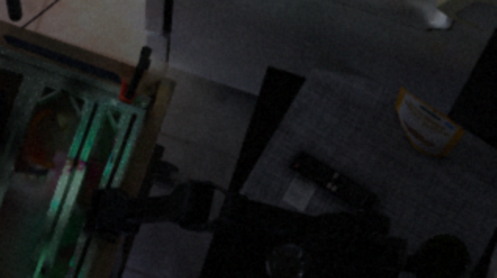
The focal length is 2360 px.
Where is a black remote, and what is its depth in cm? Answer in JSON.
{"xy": [303, 166], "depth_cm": 445.7}
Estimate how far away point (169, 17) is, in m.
4.949
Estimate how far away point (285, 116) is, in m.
4.507
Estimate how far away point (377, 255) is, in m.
4.060
